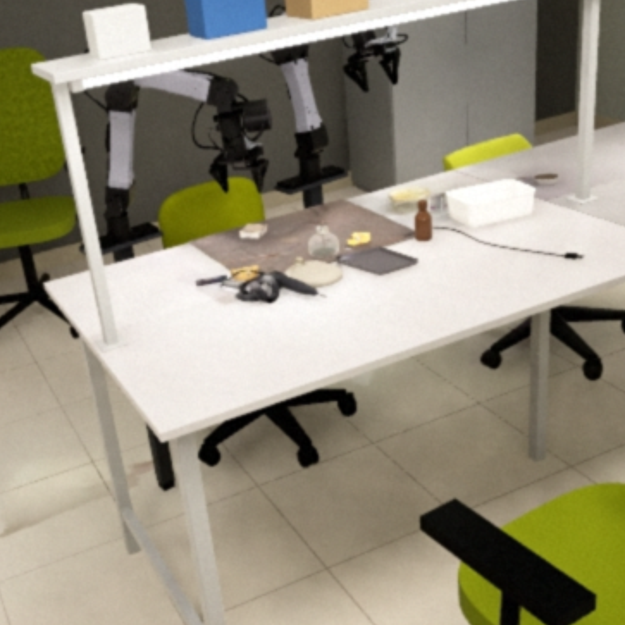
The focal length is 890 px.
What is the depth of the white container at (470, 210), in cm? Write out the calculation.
Physical size ≈ 19.8 cm
Opposite edges: (449, 211), (533, 194)
Size in the image = √((533 - 449)² + (211 - 194)²) = 86 px
Distance = focal length · physical size / size in the image = 890 · 19.8 / 86 = 204.9 cm
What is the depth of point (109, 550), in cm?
244.3
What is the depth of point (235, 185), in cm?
281.9
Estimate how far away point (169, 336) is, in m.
1.815
